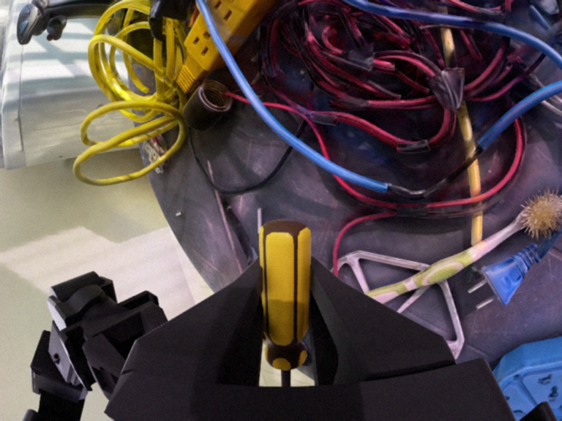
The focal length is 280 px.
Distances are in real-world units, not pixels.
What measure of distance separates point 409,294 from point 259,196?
0.167 metres

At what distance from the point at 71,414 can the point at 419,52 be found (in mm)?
695

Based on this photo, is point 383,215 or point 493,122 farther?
point 383,215

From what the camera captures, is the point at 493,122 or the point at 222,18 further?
the point at 222,18

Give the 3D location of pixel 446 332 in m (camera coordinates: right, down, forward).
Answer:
(0.135, 0.100, 0.183)

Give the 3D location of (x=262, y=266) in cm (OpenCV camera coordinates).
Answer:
(-0.7, 2.0, 9.9)

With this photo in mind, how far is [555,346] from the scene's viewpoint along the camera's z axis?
0.366ft

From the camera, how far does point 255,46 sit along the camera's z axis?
0.229 m

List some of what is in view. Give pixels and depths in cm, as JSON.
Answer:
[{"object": "yellow extension cord coil", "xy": [121, 102], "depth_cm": 22.3}, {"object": "black round socket", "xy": [198, 118], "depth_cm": 25.3}, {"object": "yellow screwdriver", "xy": [277, 246], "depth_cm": 9.3}, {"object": "blue cord", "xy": [373, 185], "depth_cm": 16.8}]

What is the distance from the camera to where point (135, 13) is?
0.261 metres

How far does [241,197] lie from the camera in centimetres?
29.1

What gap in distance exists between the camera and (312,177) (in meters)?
0.230

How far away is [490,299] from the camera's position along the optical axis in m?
0.137

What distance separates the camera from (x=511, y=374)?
124 millimetres

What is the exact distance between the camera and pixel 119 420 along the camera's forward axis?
0.098 ft

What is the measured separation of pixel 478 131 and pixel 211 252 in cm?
32.2

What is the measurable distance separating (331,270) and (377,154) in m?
0.105
